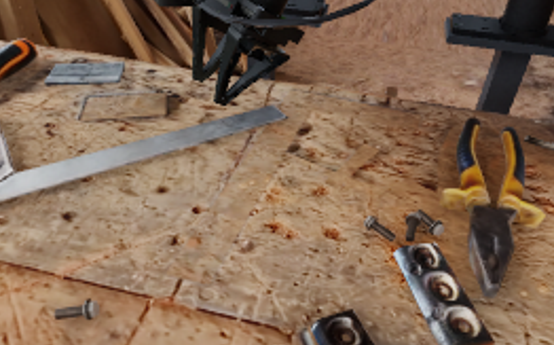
Operator: The yellow black pliers at <500, 240> — depth?
Robot: approximately 33.7 cm
Operator: what's the real distance the yellow black pliers at <500, 240> to the point at <468, 170>
Robot: approximately 7.6 cm
Operator: camera to the point at <267, 15> distance pls
Robot: approximately 39.1 cm
Operator: The point at <525, 17> farther than the point at <79, 157> by?
Robot: approximately 20.9 cm
Operator: quick q: the point at <278, 111> under 100 cm from the cam? Reply YES or NO.
Robot: YES
Operator: Camera-to-point at <487, 244> range?
Robot: approximately 33.5 cm
Operator: Could you estimate how far the point at <53, 172> is from the camera?
Robot: approximately 40.5 cm
